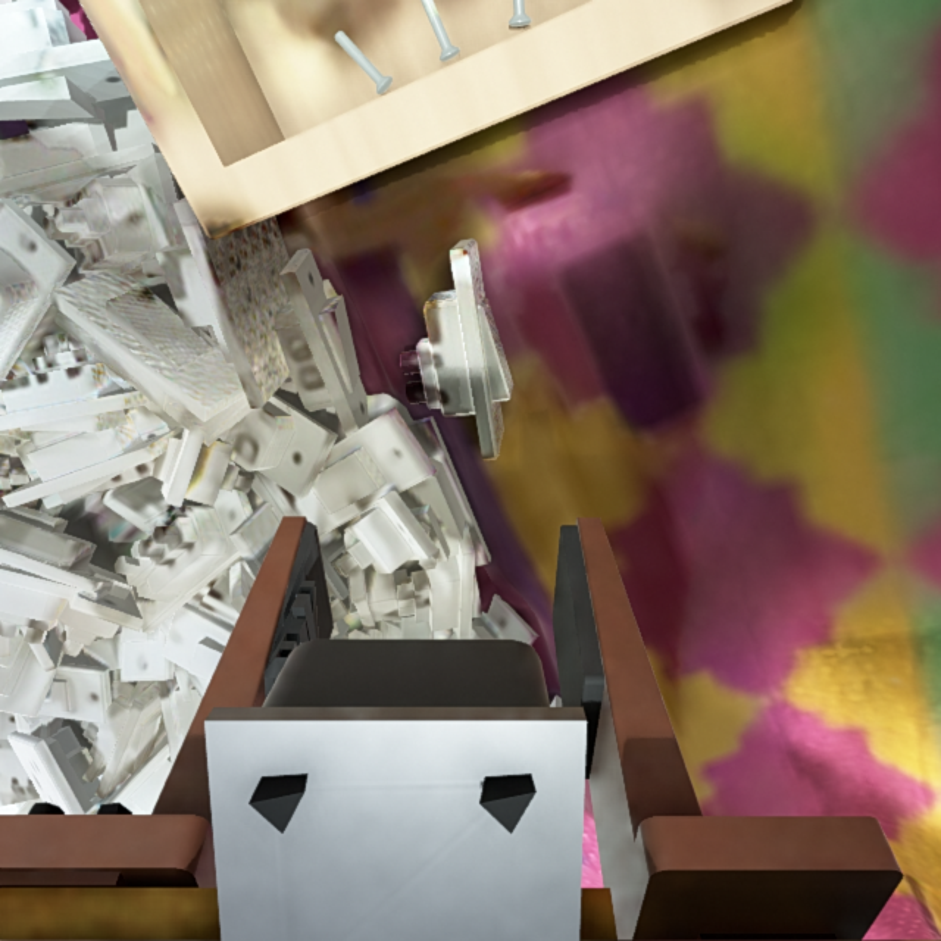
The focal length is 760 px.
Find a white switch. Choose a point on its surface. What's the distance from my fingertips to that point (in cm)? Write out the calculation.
Where the fingertips would meet: at (442, 573), depth ~ 14.6 cm
White switch: at (462, 380), depth ~ 20.0 cm
Forward = object depth - fingertip depth = 20.0 - 14.6 = 5.4 cm
Right of the fingertips ~ 0.3 cm
Down from the fingertips ~ -4.3 cm
Total distance = sqrt(forward**2 + right**2 + down**2) = sqrt(5.4**2 + 0.3**2 + (-4.3)**2) = 6.9 cm
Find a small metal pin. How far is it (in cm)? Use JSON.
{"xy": [381, 86], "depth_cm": 17.8}
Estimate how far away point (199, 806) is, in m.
0.093
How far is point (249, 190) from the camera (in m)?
0.168
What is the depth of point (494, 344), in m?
0.199
